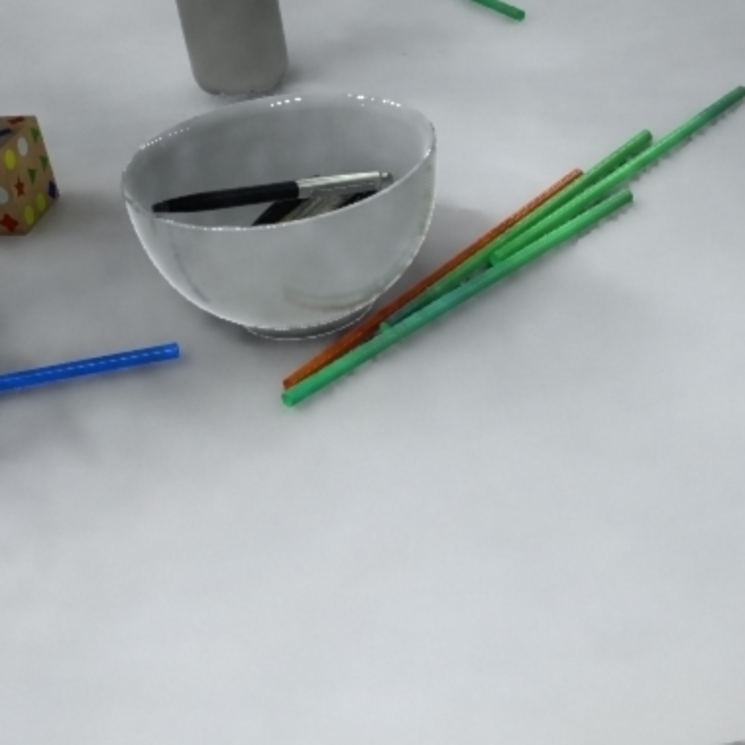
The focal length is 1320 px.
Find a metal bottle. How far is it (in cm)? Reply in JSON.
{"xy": [238, 2], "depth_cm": 88.8}
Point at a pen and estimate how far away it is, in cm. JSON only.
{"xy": [293, 191], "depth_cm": 64.8}
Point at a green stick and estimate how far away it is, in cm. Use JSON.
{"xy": [653, 152], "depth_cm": 76.6}
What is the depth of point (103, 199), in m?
0.822
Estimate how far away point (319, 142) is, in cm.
70.3
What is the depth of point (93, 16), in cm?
112.2
